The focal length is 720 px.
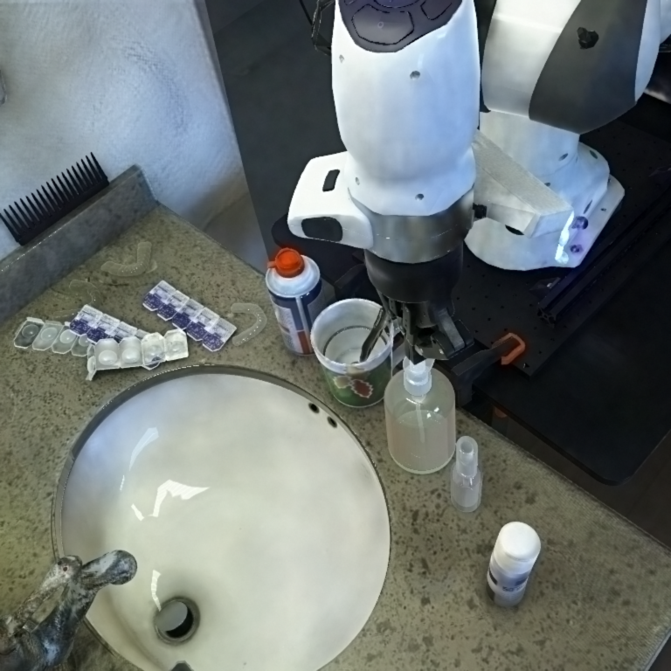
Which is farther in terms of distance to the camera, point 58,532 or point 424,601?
point 58,532

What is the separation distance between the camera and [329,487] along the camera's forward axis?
91.8 centimetres

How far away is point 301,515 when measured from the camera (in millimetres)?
925

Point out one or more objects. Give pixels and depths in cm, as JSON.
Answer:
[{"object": "clear blister strip", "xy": [120, 356], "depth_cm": 93.0}, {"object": "clear soap bottle", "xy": [430, 428], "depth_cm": 71.6}, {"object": "faucet", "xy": [17, 643], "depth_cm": 65.5}, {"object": "small translucent bottle", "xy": [466, 491], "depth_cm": 72.1}]

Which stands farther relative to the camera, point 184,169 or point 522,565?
point 184,169

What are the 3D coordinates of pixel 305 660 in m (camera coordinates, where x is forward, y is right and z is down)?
(0.819, -0.034, 0.371)

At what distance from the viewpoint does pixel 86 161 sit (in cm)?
99.5

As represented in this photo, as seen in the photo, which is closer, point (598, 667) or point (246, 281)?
point (598, 667)

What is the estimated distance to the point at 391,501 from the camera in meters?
0.788

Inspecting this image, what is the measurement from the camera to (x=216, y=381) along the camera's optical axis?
3.137 ft

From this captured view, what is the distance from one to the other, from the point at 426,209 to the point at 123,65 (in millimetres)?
671

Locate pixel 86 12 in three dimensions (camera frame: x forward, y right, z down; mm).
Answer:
(886, -308, -399)

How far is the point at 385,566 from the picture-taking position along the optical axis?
0.797m

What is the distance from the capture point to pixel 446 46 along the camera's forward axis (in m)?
0.375

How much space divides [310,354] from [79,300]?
355 mm

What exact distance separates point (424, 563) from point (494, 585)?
0.282 ft

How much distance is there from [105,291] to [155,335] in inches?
5.19

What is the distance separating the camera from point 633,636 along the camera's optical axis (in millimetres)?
681
